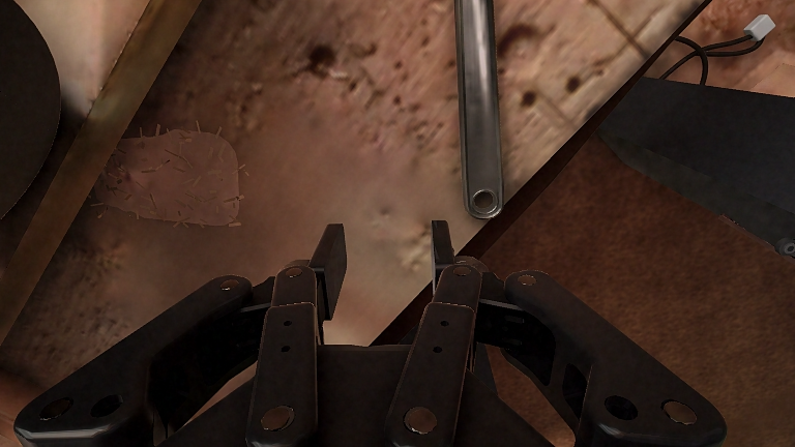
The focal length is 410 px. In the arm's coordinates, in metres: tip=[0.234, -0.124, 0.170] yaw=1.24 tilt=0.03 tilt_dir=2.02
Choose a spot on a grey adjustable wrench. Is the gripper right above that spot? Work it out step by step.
Grey adjustable wrench: pixel (475, 176)
Spot straight below the gripper: (393, 187)
Error right in the image ≈ 0.046 m
Error up in the image ≈ 0.008 m
Image right, in the arm's axes = (cos(yaw), sin(yaw)) = (cos(1.24), sin(1.24)) = (0.325, 0.946)
Image up, in the arm's axes = (-sin(yaw), cos(yaw)) = (-0.946, 0.325)
Move = error right × image right + error up × image up = 0.046 × (0.325, 0.946) + 0.008 × (-0.946, 0.325) = (0.007, 0.046) m
New position = tip + move = (0.234, -0.124) + (0.007, 0.046) = (0.241, -0.078) m
Length of the move = √(0.007² + 0.046²) = 0.047 m
Lined up (within 0.02 m)? 0.047 ≥ 0.02, so no
